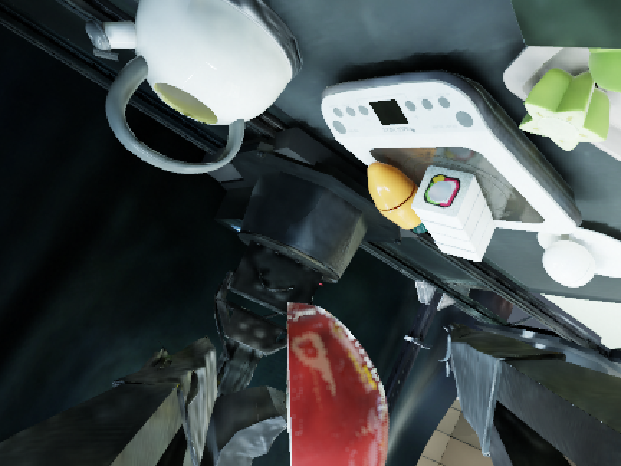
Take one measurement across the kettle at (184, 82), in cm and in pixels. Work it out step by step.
Actual size: about 14.6 cm
Endpoints: (106, 102), (301, 55)
Apparent size = sqrt((301 - 106)^2 + (102 - 55)^2) = 201 px
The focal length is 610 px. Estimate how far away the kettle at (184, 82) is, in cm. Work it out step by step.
Depth = focal length * actual size / apparent size = 610 * 14.6 / 201 = 44.3 cm
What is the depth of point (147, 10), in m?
0.42
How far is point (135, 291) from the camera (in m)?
0.78
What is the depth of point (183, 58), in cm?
41.6
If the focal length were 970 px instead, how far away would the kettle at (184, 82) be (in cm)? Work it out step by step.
Depth = focal length * actual size / apparent size = 970 * 14.6 / 201 = 70.5 cm
